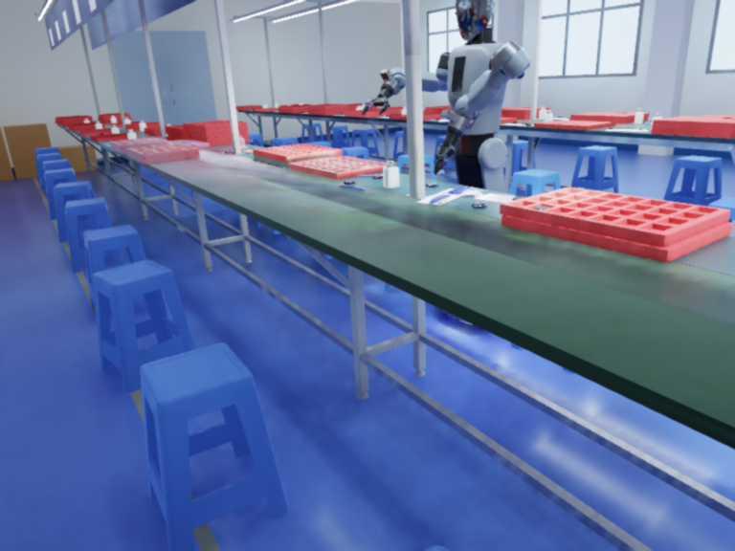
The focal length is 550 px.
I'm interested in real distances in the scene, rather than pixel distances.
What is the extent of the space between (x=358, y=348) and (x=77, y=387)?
1.252 meters

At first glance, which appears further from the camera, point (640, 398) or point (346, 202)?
point (346, 202)

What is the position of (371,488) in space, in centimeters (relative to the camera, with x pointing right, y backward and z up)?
(1.3, -169.3, -65.7)

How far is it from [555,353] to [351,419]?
1.257 m

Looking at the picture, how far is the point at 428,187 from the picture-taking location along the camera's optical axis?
2.235m

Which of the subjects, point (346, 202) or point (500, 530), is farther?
point (346, 202)

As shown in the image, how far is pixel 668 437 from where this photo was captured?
185.6 cm

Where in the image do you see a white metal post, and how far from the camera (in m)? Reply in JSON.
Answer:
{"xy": [414, 77], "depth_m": 1.905}

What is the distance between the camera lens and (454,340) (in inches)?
102.72

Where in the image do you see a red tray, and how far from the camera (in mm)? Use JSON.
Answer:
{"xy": [607, 211], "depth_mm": 1484}

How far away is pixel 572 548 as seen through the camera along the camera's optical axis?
4.744 feet

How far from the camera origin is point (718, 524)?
1498mm

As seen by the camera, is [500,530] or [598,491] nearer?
[500,530]

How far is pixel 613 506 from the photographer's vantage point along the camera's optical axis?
157.7 centimetres

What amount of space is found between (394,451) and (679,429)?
3.236 feet

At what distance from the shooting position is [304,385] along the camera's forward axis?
2287 millimetres

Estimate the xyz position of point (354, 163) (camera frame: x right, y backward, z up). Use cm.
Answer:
(-6.5, -277.6, 56.8)

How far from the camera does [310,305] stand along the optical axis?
3.091 metres

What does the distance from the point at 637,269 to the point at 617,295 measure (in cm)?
18.1
